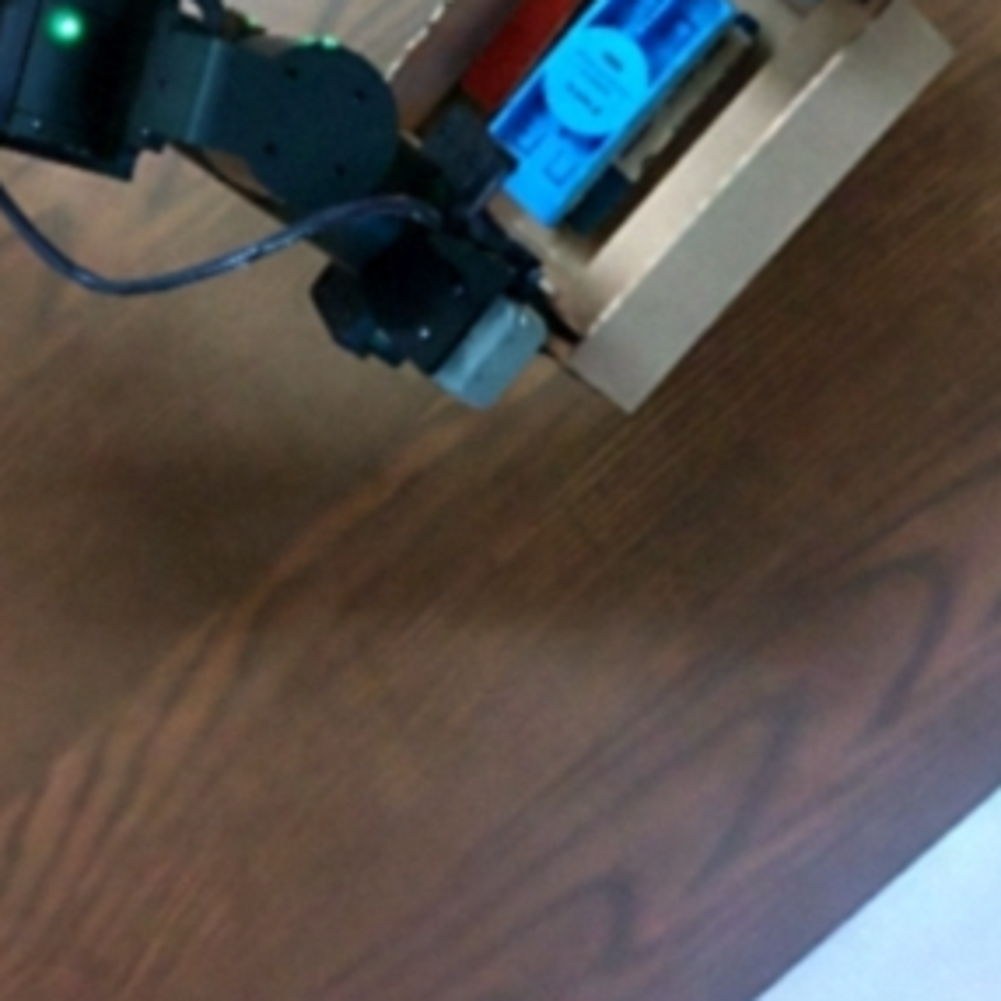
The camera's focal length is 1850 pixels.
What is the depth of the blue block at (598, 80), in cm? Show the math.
Physical span ≈ 5.7 cm
Edge pixels: (559, 45), (646, 122)
Span in pixels = √((646 − 559)² + (122 − 45)²) = 116 px
Distance = focal length × physical span / span in pixels = 1850 × 5.7 / 116 = 90.9 cm
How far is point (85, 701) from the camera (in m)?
1.011
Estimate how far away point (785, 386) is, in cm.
97.0
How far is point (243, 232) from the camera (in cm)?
98.9
